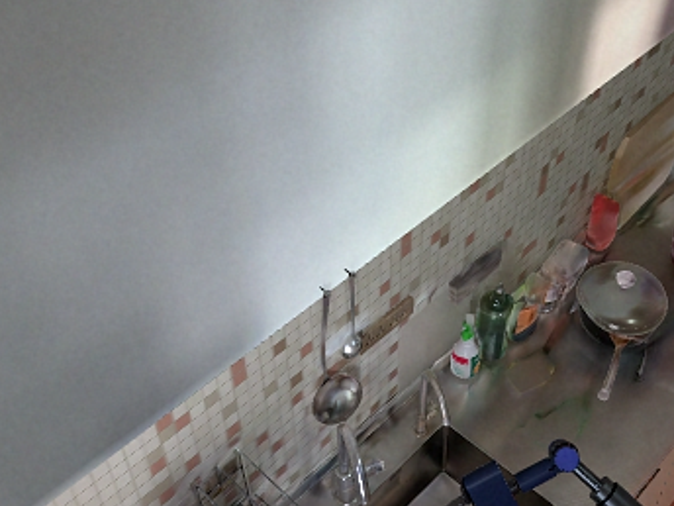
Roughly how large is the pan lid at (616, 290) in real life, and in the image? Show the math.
Real size ≈ 24.5 cm
Endpoints: (592, 266), (654, 328)
Size in the image = √((654 - 592)² + (328 - 266)²) = 88 px
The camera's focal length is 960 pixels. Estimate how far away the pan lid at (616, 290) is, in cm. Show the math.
Distance from the camera = focal length × real size / size in the image = 960 × 24.5 / 88 = 267.3 cm
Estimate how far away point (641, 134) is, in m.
2.834
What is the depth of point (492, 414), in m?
2.476
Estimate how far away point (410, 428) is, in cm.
242.9
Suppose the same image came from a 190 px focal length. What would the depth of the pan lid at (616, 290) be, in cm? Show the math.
Distance from the camera = focal length × real size / size in the image = 190 × 24.5 / 88 = 52.9 cm
